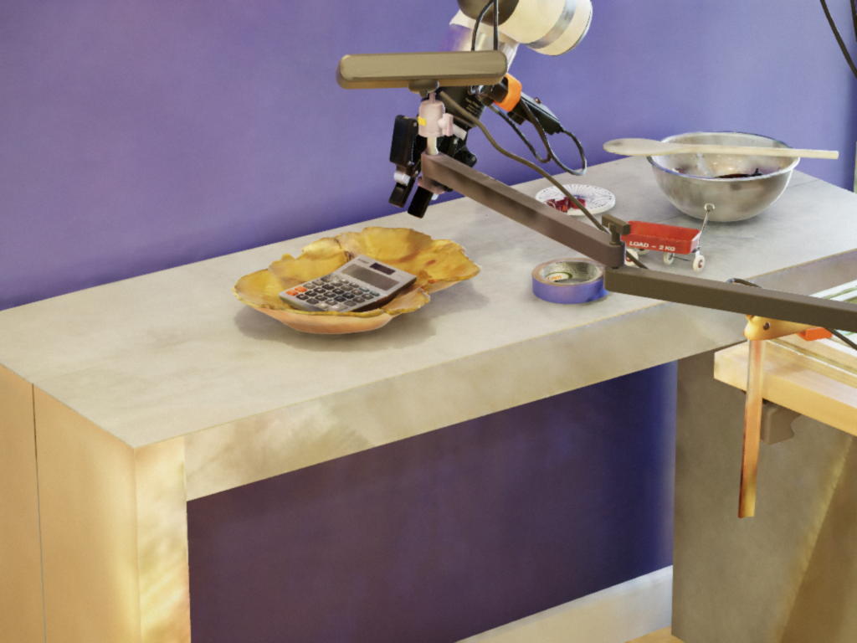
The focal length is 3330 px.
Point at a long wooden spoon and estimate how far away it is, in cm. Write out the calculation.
Pixel: (673, 148)
Opposite edges: (602, 146), (805, 149)
Apparent span = sqrt((805 - 602)^2 + (149 - 146)^2) = 203 px
Real span ≈ 26.0 cm
Distance = focal length * real span / apparent span = 3330 * 26.0 / 203 = 426.5 cm
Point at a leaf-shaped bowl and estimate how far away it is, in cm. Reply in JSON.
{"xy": [379, 245], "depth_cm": 410.7}
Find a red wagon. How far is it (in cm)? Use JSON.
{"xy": [656, 241], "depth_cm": 411.0}
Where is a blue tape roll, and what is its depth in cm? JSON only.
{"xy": [570, 296], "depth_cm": 400.6}
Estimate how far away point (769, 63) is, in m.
4.679
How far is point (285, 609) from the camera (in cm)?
442.8
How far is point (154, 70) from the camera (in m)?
4.029
